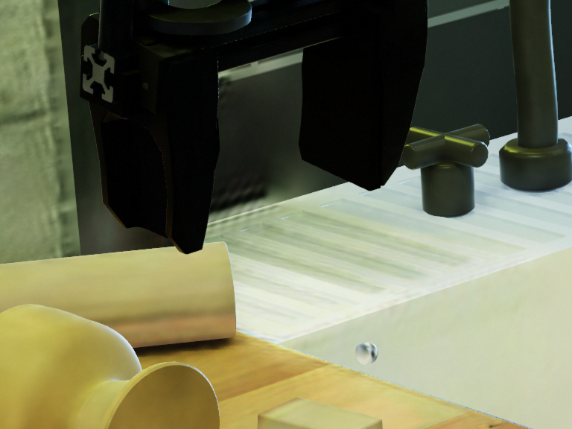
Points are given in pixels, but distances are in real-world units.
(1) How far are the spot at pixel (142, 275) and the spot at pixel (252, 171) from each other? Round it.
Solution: 0.15 m
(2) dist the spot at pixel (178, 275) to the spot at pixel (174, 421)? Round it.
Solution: 0.13 m
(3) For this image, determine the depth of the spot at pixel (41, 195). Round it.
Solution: 0.93 m
